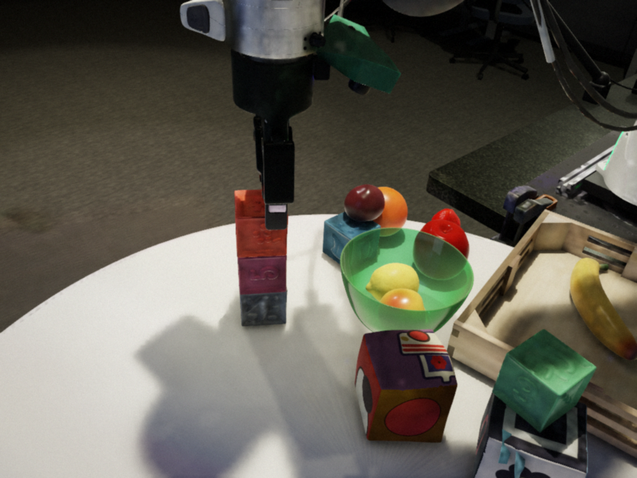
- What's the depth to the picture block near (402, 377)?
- 517 mm
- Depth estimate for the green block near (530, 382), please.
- 469 mm
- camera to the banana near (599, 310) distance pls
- 668 mm
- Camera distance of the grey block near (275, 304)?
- 655 mm
